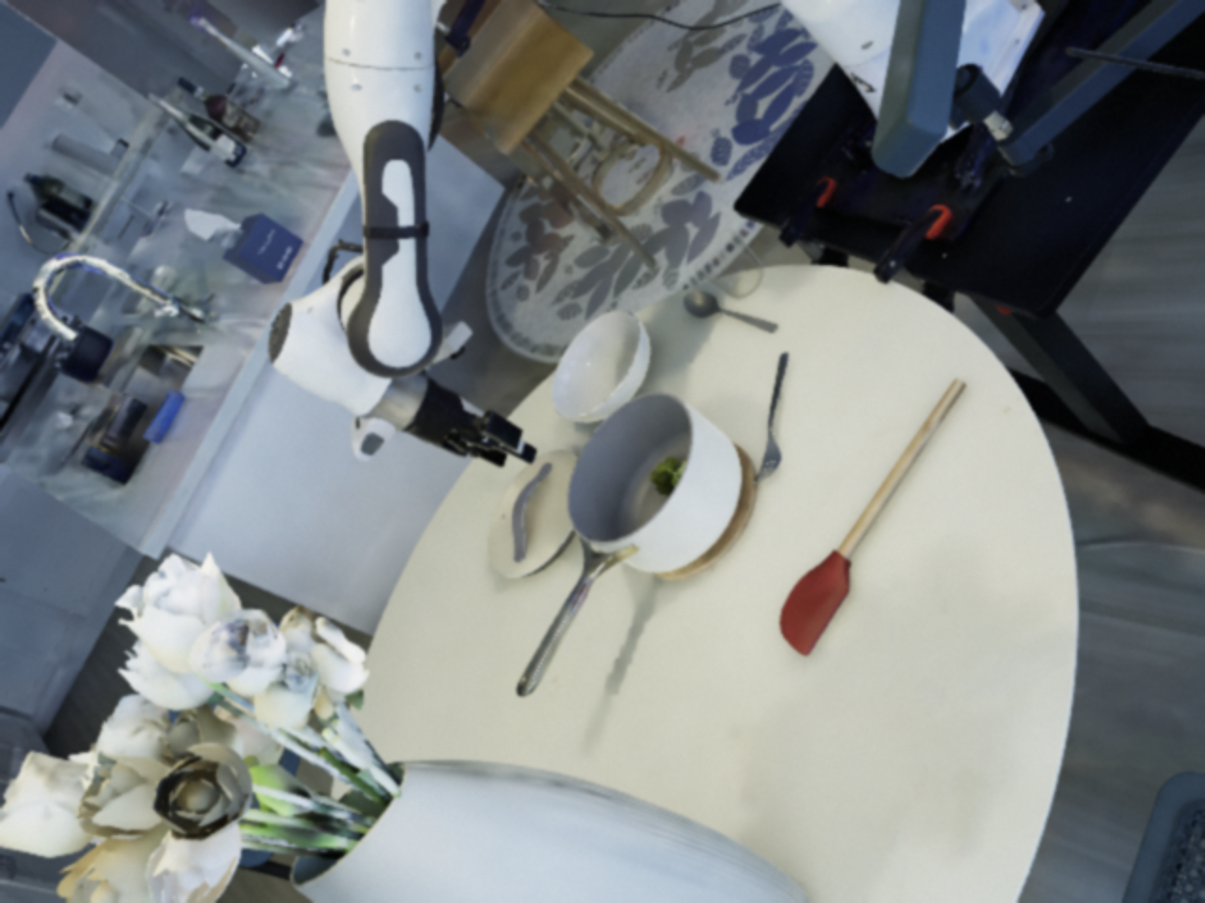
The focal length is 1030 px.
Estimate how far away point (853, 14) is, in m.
1.122
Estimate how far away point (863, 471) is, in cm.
111.3
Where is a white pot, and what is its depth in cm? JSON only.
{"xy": [639, 441], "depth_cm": 131.3}
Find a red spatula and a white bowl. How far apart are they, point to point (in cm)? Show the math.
Red spatula: at (823, 589), depth ~ 106.0 cm
White bowl: at (618, 367), depth ~ 152.7 cm
Gap in the image plane ~ 33.4 cm
Depth gap = 152.7 - 106.0 = 46.7 cm
Total distance = sqrt(gap in the image plane**2 + depth gap**2) = sqrt(33.4**2 + 46.7**2) = 57.4 cm
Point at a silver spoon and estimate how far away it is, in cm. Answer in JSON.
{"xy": [705, 300], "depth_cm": 145.5}
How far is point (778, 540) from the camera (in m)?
1.152
